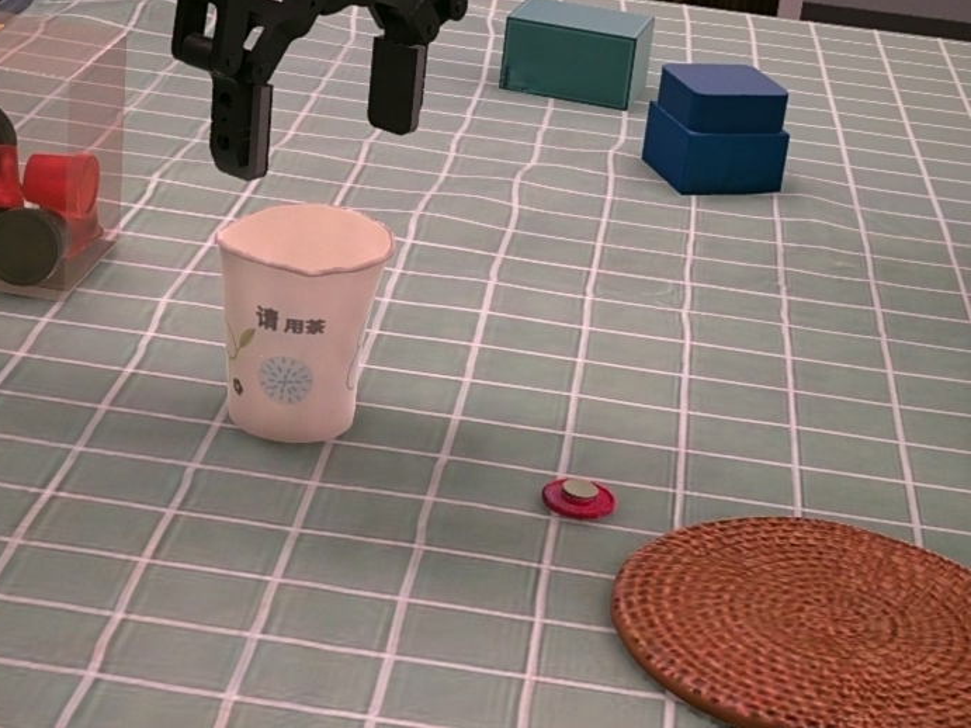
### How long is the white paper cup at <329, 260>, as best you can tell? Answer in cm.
I'd put the white paper cup at <329, 260> at 10.1 centimeters.

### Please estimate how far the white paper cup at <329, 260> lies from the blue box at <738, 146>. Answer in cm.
Around 37.5 centimeters.

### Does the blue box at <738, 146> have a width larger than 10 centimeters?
no

